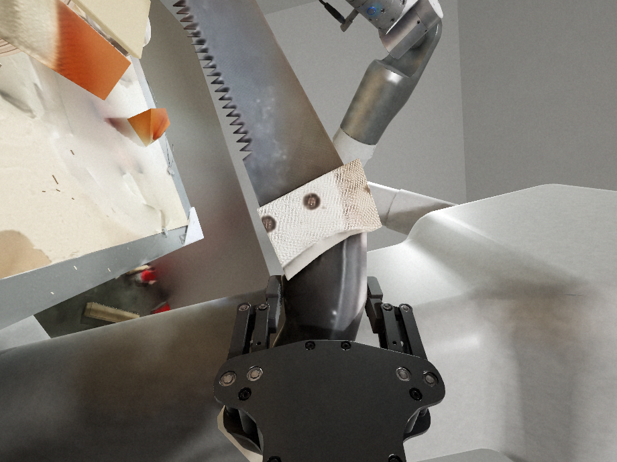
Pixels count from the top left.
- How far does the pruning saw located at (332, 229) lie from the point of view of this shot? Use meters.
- 0.147m
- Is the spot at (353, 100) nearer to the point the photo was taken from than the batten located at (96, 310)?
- yep
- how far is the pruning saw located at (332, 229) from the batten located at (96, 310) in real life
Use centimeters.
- 108.6cm
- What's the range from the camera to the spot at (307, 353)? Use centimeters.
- 10.5cm
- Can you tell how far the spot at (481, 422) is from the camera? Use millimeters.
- 179mm
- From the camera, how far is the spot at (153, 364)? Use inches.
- 8.4in
